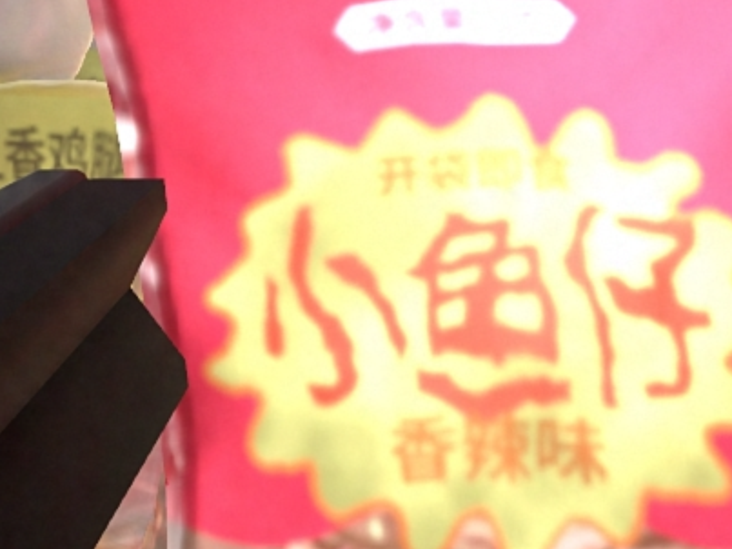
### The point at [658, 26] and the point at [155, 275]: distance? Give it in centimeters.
About 6.2 centimeters.

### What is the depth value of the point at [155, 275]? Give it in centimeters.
About 11.8 centimeters.

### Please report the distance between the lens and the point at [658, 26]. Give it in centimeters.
About 11.2 centimeters.

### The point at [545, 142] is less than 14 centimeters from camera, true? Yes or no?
Yes.

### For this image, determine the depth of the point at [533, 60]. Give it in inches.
About 4.4 inches.

